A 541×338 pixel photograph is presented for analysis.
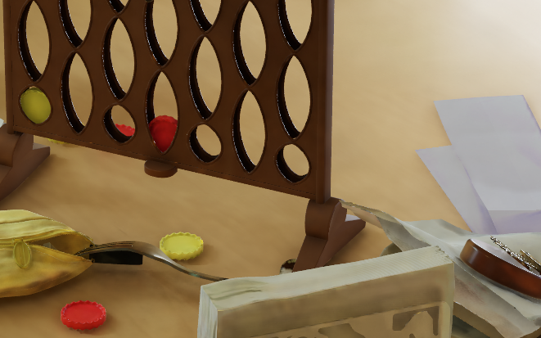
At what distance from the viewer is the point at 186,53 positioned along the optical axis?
94.40 inches

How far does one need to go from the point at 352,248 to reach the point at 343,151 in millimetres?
150

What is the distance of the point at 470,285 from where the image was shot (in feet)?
7.575

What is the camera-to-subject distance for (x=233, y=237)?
2.455m

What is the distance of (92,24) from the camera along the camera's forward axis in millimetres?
2422

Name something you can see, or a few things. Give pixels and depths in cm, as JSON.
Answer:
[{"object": "pale lavender paper", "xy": [490, 144], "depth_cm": 258.4}, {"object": "red disc", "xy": [87, 309], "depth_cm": 235.3}, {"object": "brown game rack", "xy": [324, 233], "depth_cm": 240.0}]

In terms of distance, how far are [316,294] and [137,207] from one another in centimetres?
45.9

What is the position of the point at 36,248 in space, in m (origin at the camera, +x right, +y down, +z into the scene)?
(-0.167, 0.057, 2.376)

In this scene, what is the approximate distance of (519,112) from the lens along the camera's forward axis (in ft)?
8.634

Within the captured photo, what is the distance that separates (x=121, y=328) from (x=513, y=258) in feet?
0.913

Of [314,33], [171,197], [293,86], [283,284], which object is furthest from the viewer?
[293,86]

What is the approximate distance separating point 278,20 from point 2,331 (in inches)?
11.52

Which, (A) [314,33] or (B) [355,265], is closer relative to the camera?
(B) [355,265]

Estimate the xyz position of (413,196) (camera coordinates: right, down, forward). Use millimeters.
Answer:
(108, 21, 2513)

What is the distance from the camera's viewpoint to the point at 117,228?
8.089 feet

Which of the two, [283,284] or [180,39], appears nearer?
[283,284]

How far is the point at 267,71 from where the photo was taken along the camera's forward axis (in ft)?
7.790

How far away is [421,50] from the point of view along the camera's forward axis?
2.733m
